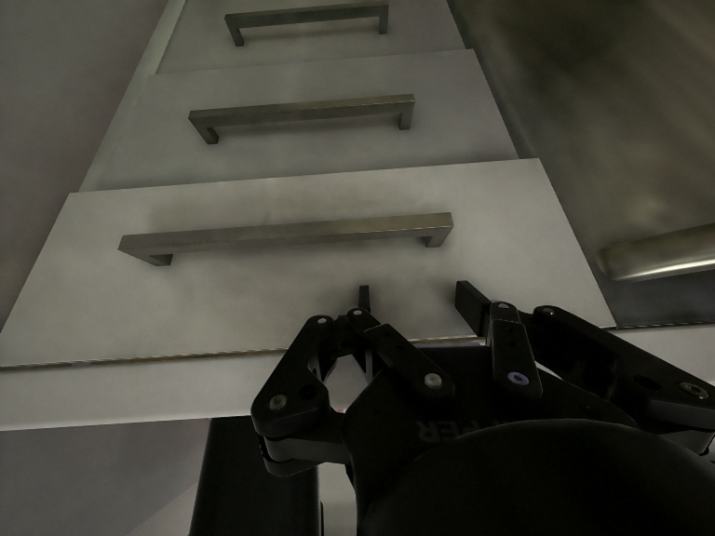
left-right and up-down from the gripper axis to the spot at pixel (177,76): left by 29.3 centimeters and up by 22.0 centimeters
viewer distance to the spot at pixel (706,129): 24.6 centimeters
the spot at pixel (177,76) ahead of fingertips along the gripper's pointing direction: 22.1 centimeters
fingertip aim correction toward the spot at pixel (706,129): right by 33.3 centimeters and up by 13.3 centimeters
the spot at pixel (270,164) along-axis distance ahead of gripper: 11.6 centimeters
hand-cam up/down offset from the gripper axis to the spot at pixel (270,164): up by 9.9 centimeters
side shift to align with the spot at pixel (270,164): left by 13.8 centimeters
